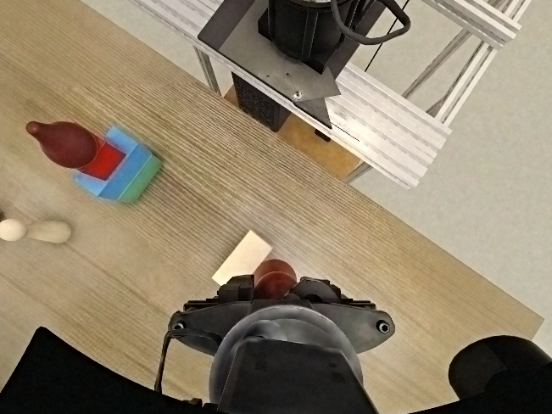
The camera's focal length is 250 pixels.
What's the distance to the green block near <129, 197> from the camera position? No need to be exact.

Roughly 10 inches from the viewpoint.

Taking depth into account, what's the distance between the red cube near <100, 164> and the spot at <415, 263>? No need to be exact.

13 inches or so.

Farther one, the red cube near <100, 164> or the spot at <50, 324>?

The spot at <50, 324> lies farther out.

